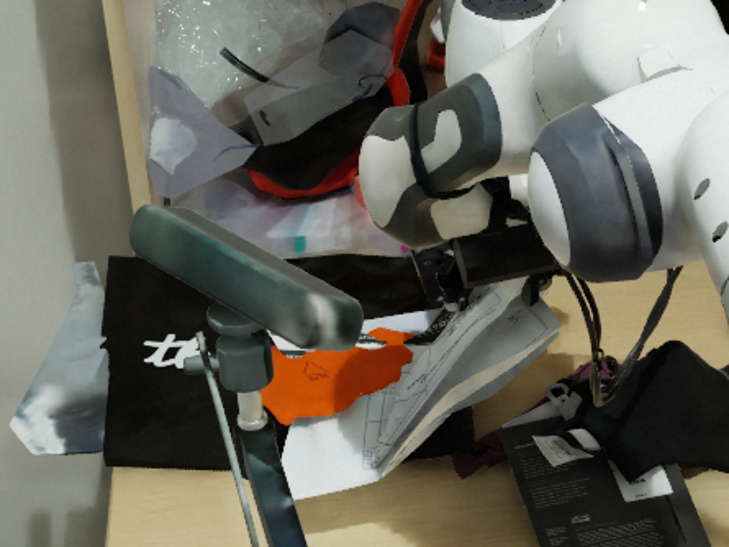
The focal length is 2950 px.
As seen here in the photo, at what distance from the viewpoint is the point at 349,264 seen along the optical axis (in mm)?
2585

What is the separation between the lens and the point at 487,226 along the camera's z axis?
81.24 inches

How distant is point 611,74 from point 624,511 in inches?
24.36

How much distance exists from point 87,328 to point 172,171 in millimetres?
174

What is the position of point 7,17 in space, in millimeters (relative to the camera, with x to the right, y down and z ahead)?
(-341, -245, 2822)

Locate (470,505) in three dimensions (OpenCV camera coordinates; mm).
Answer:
(84, 183, 2321)

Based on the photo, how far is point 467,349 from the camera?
92.41 inches

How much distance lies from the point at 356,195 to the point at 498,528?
49.9cm

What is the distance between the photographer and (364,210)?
269.1 centimetres

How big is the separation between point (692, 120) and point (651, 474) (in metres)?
0.69

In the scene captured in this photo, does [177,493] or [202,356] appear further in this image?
[177,493]

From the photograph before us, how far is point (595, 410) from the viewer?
7.567 ft

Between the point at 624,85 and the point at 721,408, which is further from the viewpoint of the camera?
the point at 721,408

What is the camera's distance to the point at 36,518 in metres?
3.13

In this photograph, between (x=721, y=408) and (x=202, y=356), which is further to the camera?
(x=721, y=408)

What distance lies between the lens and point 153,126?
267.2cm

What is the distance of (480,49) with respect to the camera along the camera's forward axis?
2081 millimetres

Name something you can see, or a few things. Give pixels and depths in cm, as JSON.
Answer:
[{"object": "white papers", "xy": [331, 457], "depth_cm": 229.7}, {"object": "dark purple cloth", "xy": [462, 464], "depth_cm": 236.3}]
